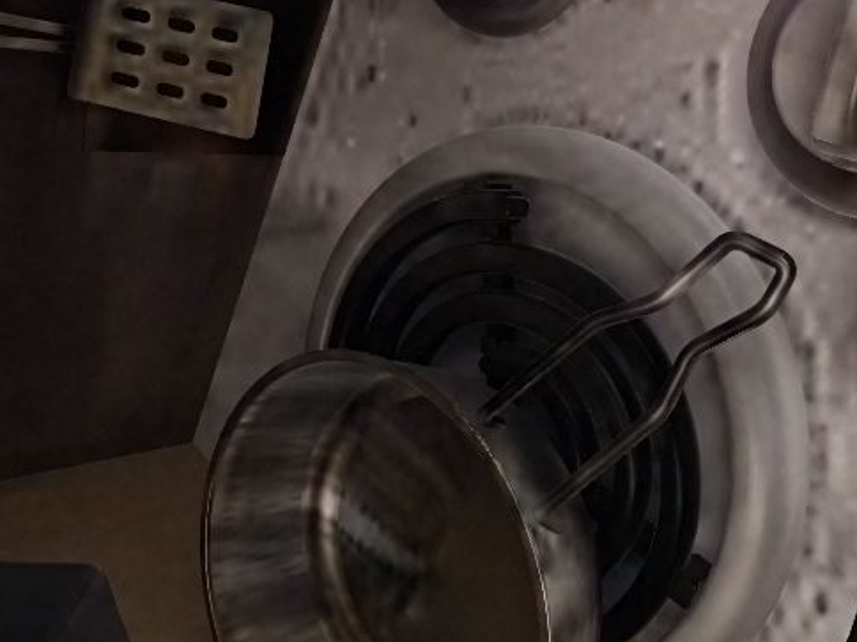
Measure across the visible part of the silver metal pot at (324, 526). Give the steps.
Actual span ≈ 7.5 cm
Edges: (269, 369), (594, 537)
Apparent span = √((594 - 269)² + (537 - 369)²) = 366 px
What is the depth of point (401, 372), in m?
0.193
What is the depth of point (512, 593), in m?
0.218
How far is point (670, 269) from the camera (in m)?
0.201
